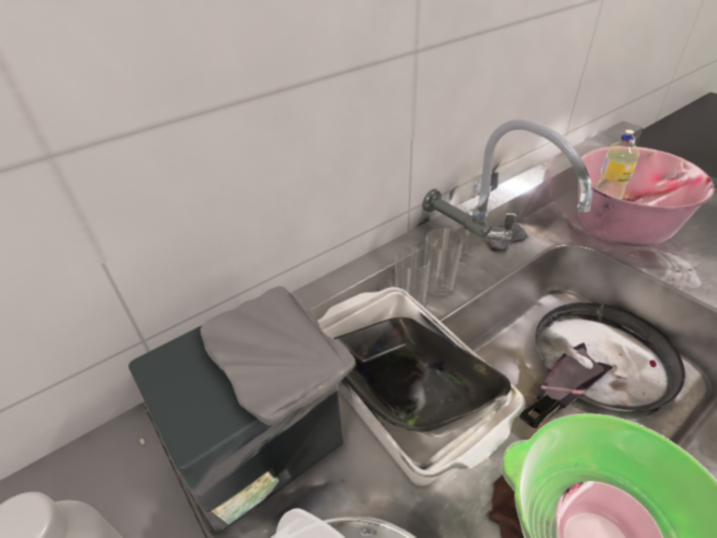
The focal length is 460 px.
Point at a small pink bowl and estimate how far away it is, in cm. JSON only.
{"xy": [624, 504], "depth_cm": 60.7}
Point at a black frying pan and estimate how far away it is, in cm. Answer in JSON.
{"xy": [624, 394], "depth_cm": 91.1}
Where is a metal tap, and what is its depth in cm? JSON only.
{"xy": [476, 221], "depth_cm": 91.2}
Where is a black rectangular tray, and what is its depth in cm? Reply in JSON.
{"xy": [438, 394], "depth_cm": 72.5}
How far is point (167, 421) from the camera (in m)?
0.562
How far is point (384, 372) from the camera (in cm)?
79.4
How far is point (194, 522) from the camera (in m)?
0.639
